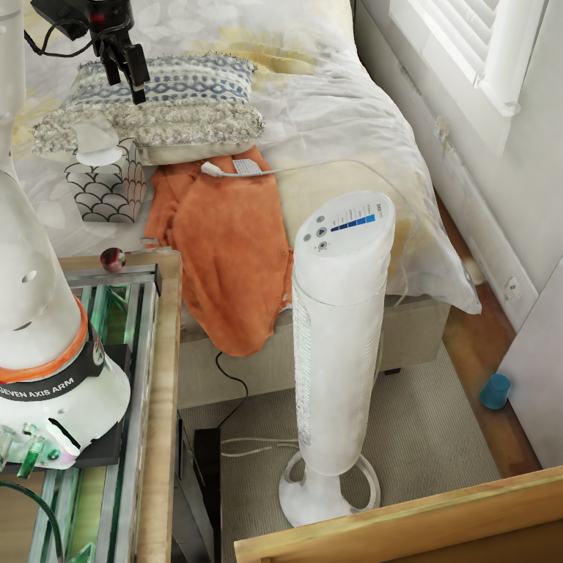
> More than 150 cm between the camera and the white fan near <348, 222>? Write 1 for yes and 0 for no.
0
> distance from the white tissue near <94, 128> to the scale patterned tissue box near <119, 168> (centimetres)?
around 11 cm
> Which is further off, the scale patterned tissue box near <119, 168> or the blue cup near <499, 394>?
the blue cup
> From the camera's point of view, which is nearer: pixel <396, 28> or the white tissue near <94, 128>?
the white tissue near <94, 128>
